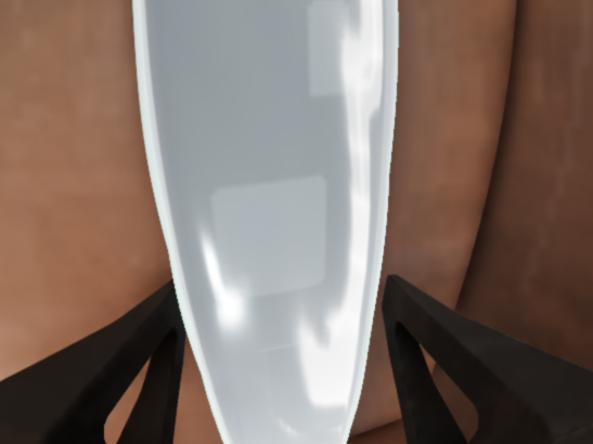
**What's the offset between my fingertips and the spot at pixel <570, 65>, per axis of my own frame? Reply in plain English.**
0.09 m to the right, 0.07 m up and 0.01 m forward in the gripper frame.

**To get the tool pointing straight at the spot at pixel <526, 49>, which way do I go and by how much? Answer in a sentence.**
Slide 0.08 m to the right and 0.07 m up.

**How far away from the viewer does the spot at pixel <526, 49> sit? Answer in a sentence.**
I'd estimate 0.11 m.

